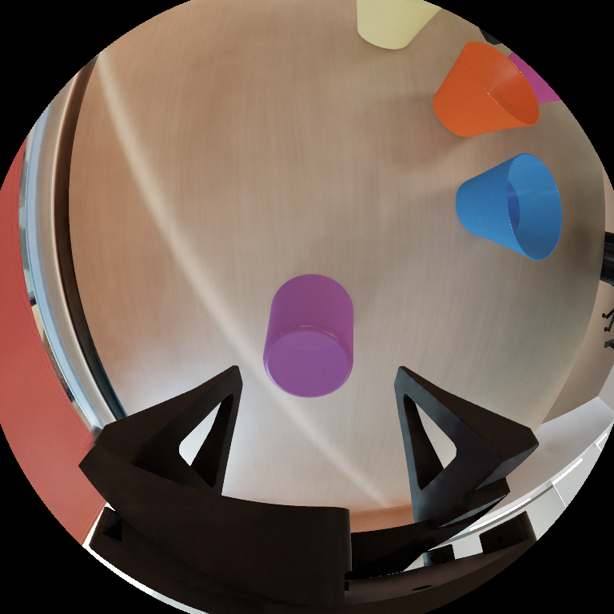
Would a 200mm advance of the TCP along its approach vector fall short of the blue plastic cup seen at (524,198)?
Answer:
Nope
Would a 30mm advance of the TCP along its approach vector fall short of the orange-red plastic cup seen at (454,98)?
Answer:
Yep
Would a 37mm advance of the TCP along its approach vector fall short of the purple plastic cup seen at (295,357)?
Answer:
Nope
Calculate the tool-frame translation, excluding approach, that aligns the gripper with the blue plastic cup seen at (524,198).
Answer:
The gripper should go 185mm right and 118mm up.
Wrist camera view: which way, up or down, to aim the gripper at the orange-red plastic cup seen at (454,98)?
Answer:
That's a move up.
